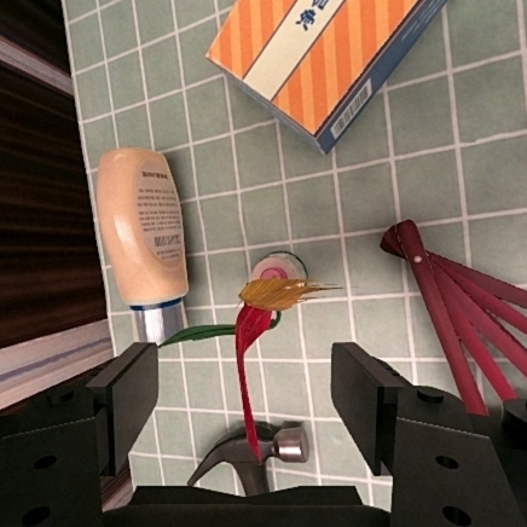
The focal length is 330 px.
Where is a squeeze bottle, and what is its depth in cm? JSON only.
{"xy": [146, 184], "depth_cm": 24.0}
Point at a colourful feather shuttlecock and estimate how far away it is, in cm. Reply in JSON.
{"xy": [283, 267], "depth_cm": 24.4}
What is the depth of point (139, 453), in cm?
32.6
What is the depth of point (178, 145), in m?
0.285
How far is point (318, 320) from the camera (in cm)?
25.3
